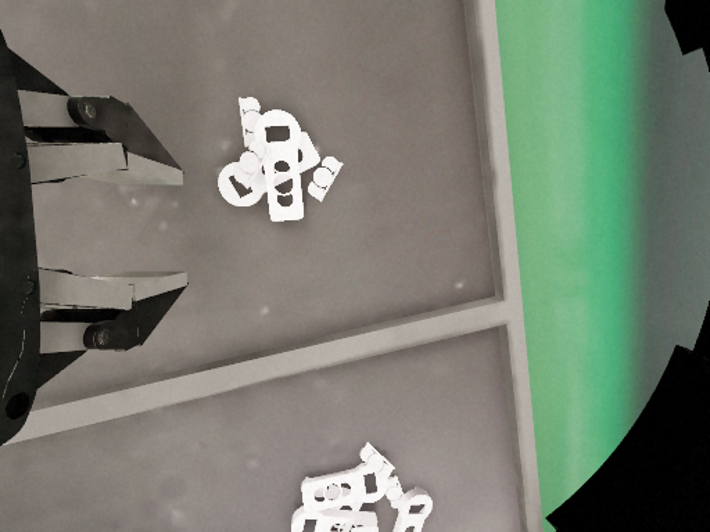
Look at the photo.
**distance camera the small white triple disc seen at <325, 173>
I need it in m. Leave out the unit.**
0.203

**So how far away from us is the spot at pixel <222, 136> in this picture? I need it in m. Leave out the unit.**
0.195

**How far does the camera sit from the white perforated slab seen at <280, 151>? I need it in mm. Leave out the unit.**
189

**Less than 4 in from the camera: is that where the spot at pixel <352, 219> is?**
no

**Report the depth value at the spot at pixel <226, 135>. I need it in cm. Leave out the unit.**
19.5

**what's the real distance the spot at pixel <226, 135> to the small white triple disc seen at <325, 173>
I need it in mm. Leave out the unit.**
58

